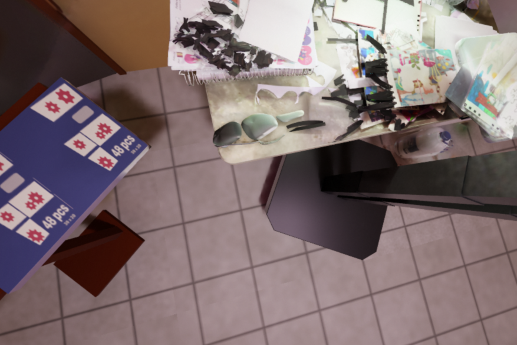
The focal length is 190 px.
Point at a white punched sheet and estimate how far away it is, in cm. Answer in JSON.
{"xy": [278, 15], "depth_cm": 40.9}
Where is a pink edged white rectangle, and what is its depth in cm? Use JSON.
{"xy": [349, 12], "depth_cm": 45.8}
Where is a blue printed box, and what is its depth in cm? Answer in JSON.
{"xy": [92, 150], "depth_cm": 46.2}
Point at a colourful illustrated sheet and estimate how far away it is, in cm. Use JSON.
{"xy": [420, 78], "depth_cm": 44.3}
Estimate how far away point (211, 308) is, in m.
1.088
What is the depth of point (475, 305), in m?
1.240
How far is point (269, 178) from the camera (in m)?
1.207
